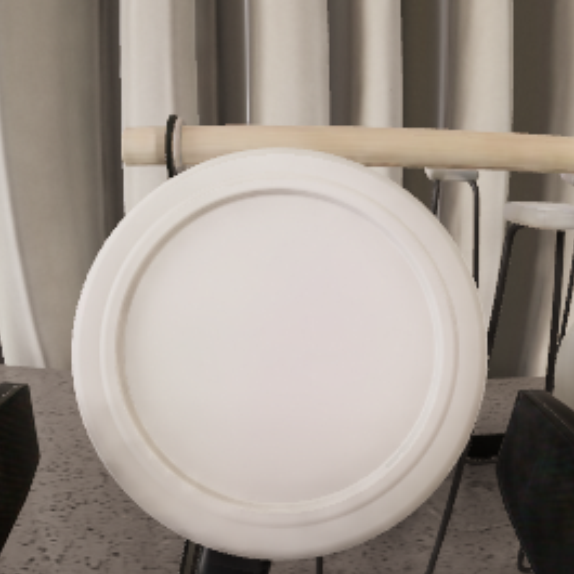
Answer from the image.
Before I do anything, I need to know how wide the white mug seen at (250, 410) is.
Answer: 83 millimetres
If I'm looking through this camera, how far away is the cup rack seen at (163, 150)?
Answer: 189 millimetres
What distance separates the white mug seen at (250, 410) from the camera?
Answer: 110 millimetres
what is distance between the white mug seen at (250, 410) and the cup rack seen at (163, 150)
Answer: 105 millimetres
